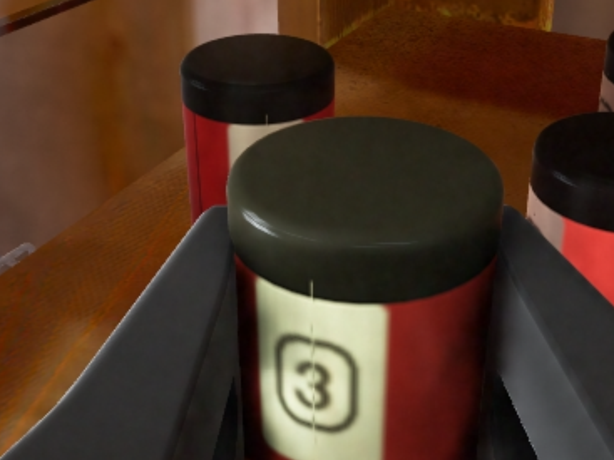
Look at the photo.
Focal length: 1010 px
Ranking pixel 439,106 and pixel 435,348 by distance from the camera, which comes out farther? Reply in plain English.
In this photo, of pixel 439,106 and pixel 435,348, the more distant one is pixel 439,106.
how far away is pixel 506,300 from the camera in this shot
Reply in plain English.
In this image, the depth of pixel 506,300 is roughly 76 mm.
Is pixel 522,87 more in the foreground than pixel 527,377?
no
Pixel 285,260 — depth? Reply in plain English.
The camera's distance to pixel 285,260 comes out to 74 mm.
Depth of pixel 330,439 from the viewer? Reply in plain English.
The image puts pixel 330,439 at a depth of 81 mm.
